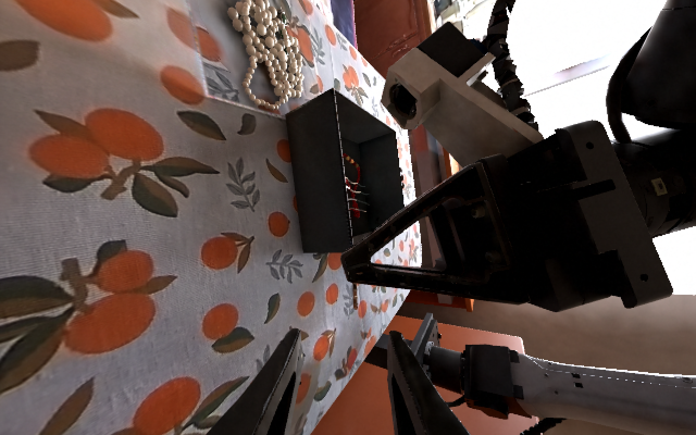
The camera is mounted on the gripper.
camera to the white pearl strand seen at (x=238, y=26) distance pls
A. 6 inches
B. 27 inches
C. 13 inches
A
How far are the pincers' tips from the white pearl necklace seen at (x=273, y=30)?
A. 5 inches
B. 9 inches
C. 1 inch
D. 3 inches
B
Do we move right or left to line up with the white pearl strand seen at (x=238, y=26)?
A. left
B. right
A
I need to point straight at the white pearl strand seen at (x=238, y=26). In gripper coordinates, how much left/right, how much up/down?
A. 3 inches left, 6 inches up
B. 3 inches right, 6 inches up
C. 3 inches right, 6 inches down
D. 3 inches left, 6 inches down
A
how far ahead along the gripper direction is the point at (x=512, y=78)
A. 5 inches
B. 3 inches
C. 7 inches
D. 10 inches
B
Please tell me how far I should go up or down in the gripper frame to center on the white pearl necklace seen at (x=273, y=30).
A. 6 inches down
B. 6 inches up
B
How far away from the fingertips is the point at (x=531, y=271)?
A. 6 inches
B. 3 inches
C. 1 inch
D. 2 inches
B
